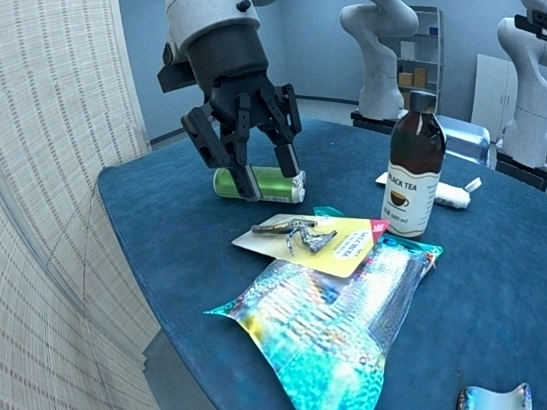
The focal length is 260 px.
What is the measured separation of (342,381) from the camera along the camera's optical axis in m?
0.14

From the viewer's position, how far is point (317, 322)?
7.12 inches

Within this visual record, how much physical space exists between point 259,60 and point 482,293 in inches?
13.83

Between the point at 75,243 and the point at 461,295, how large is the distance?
856 millimetres

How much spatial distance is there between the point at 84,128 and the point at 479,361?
897 millimetres

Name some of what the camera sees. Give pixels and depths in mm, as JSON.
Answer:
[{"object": "teal plastic pack", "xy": [340, 324], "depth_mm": 175}, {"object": "white tube", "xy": [460, 197], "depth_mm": 337}, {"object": "dark bottle", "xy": [409, 199], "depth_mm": 257}, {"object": "yellow razor card pack", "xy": [317, 241], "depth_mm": 252}]

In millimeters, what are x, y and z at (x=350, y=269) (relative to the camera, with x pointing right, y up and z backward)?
(66, -55, -207)

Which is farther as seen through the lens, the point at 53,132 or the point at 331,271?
the point at 53,132

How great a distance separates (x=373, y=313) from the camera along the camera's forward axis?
7.21 inches

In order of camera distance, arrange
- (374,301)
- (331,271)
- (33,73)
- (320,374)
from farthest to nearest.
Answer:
(33,73) → (331,271) → (374,301) → (320,374)

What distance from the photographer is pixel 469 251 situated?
0.28m

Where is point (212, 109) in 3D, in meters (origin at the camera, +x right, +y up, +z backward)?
(-0.055, 0.087, -0.218)

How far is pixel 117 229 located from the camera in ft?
1.30

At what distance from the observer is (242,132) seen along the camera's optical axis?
0.745 ft

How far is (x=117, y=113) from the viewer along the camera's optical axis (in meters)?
0.65

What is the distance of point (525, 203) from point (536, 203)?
0.140 feet

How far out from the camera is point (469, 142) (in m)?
0.59

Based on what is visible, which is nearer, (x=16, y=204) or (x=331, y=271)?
(x=331, y=271)
